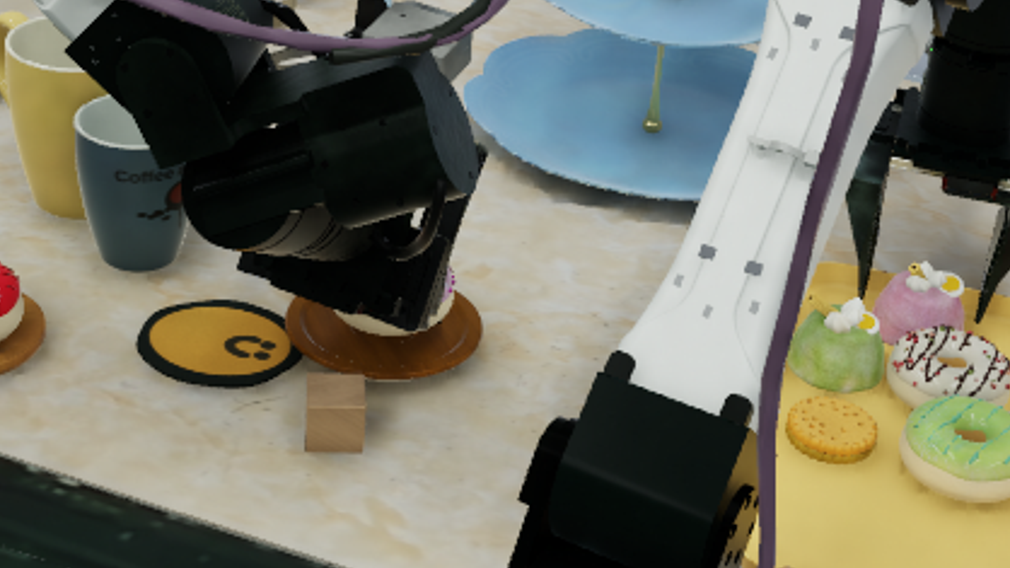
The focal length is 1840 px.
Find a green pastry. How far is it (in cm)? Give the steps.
Pixel: (844, 334)
Edge pixels: (832, 391), (842, 304)
Span in the image = √((842 − 832)² + (391 − 304)²) = 88 px
True span ≈ 5.0 cm
Distance = focal length × true span / span in the image = 1840 × 5.0 / 88 = 104.5 cm
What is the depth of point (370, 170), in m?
0.790
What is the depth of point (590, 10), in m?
1.198
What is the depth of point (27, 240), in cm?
108.3
